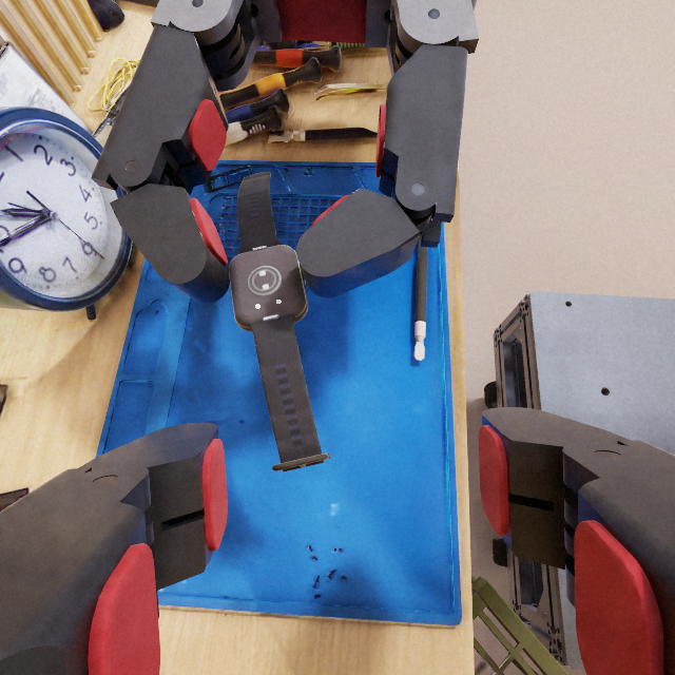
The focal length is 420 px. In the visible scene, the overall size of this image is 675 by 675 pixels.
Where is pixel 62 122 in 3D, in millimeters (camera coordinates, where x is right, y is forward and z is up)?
(-161, 246, 126)

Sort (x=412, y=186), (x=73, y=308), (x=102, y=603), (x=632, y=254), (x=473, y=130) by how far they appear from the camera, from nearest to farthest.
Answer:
(x=102, y=603) → (x=412, y=186) → (x=73, y=308) → (x=632, y=254) → (x=473, y=130)

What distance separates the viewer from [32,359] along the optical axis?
0.293 metres

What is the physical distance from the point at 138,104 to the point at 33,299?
12.4cm

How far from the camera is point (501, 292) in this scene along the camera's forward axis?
1.134m

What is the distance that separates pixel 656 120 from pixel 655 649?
5.790 ft

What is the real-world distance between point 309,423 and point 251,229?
11.3 cm

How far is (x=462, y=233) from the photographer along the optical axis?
1.203 m

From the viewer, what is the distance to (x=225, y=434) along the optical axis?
0.885ft

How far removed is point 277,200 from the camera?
1.100 feet

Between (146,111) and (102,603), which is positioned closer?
(102,603)

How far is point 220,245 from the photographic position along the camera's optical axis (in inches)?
8.94

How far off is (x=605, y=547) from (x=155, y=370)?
272mm

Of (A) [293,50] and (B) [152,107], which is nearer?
(B) [152,107]

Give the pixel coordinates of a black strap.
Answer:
(290, 436)

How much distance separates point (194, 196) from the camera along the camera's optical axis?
33.7cm

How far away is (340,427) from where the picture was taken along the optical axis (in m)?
0.270

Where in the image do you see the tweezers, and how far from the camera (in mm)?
(361, 89), 372 mm

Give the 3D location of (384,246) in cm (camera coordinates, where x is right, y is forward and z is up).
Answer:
(2.2, 19.2, 4.2)
